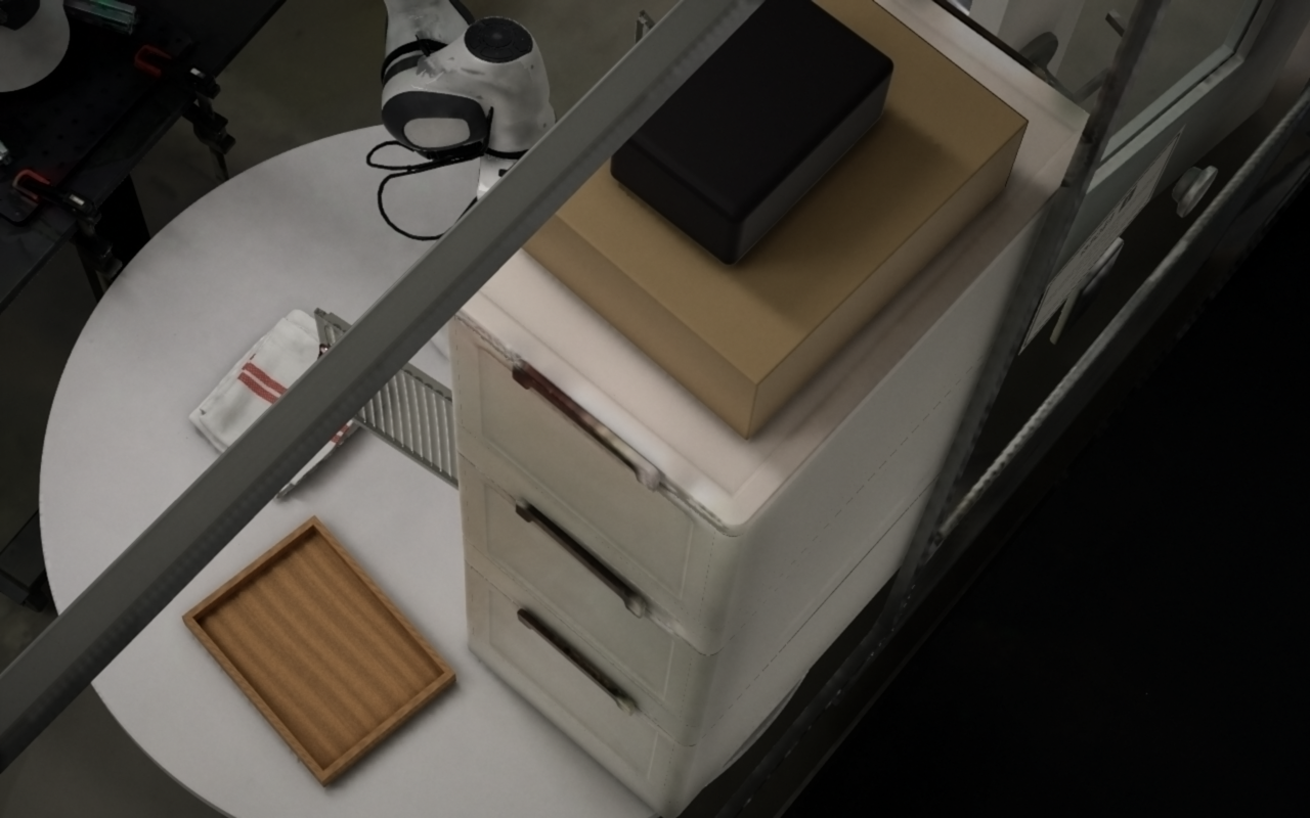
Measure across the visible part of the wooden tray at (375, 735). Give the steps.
Physical size ≈ 17.1 cm
Edges: (321, 780), (448, 676)
Size in the image = sqrt((448 - 321)^2 + (780 - 676)^2) = 164 px
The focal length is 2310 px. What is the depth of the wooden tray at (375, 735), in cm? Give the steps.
Depth = focal length * physical size / size in the image = 2310 * 17.1 / 164 = 240.9 cm
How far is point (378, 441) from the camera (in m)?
2.59
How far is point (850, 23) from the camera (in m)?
1.76
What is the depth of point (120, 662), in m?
2.47
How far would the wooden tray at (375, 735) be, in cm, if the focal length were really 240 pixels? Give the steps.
Depth = focal length * physical size / size in the image = 240 * 17.1 / 164 = 25.0 cm
